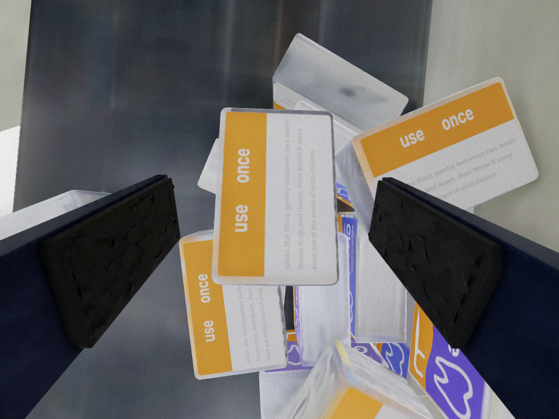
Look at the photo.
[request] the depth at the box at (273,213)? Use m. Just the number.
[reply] 0.108
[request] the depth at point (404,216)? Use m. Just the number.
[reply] 0.069
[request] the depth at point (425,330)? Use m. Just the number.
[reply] 0.139
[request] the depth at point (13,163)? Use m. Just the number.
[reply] 0.583
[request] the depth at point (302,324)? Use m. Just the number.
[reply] 0.153
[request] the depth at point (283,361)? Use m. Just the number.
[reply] 0.141
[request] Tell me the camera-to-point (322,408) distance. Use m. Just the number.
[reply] 0.119
